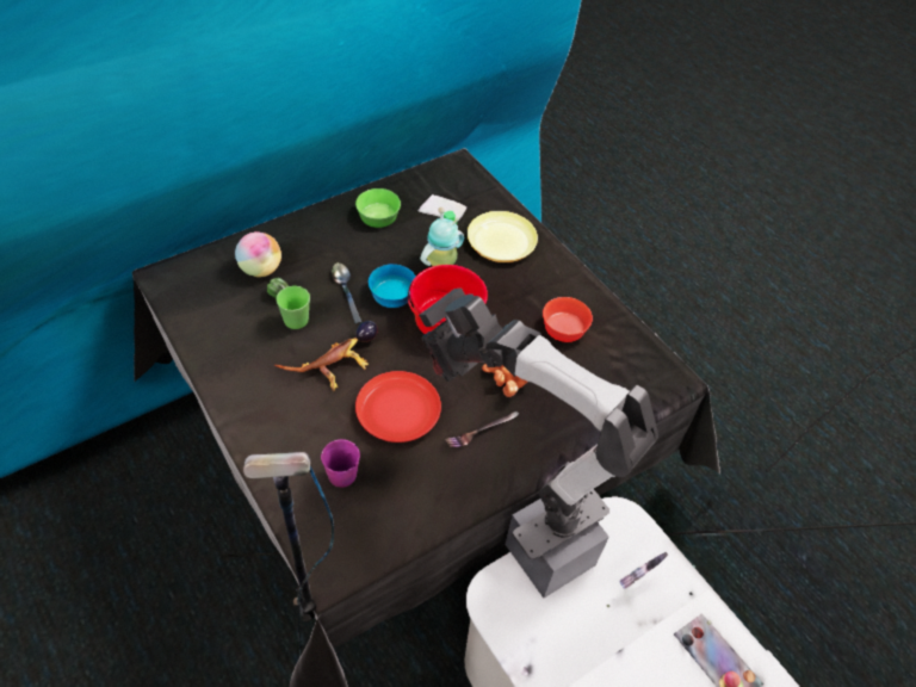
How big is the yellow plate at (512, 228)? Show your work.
Real span ~ 18.3 cm
Edge pixels: (467, 236), (537, 236)
Apparent span = 537 - 467 = 70 px
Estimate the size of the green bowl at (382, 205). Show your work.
Real span ~ 11.2 cm
Edge pixels: (356, 208), (399, 208)
Apparent span = 399 - 356 = 43 px
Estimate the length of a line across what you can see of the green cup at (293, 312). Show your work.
Real span ~ 9.9 cm
Edge pixels: (293, 286), (293, 328)
Apparent span = 328 - 286 = 42 px
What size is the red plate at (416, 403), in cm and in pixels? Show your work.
Real span ~ 18.6 cm
Edge pixels: (355, 406), (441, 406)
Apparent span = 441 - 355 = 86 px
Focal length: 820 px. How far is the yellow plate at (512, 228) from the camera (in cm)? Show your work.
Distance from the camera = focal length * real span / apparent span = 820 * 18.3 / 70 = 214.4 cm
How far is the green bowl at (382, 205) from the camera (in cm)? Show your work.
Distance from the camera = focal length * real span / apparent span = 820 * 11.2 / 43 = 213.6 cm
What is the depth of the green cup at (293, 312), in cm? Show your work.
Distance from the camera = focal length * real span / apparent span = 820 * 9.9 / 42 = 193.3 cm
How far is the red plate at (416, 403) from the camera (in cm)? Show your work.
Distance from the camera = focal length * real span / apparent span = 820 * 18.6 / 86 = 177.3 cm
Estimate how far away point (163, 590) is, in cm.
208.2
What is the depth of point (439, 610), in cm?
209.5
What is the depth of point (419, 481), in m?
1.691
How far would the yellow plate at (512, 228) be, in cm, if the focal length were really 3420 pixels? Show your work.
Distance from the camera = focal length * real span / apparent span = 3420 * 18.3 / 70 = 894.1 cm
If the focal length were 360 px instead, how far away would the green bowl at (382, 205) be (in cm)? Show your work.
Distance from the camera = focal length * real span / apparent span = 360 * 11.2 / 43 = 93.8 cm
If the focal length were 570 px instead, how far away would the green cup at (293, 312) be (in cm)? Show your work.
Distance from the camera = focal length * real span / apparent span = 570 * 9.9 / 42 = 134.4 cm
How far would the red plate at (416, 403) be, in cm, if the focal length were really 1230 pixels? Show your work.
Distance from the camera = focal length * real span / apparent span = 1230 * 18.6 / 86 = 266.0 cm
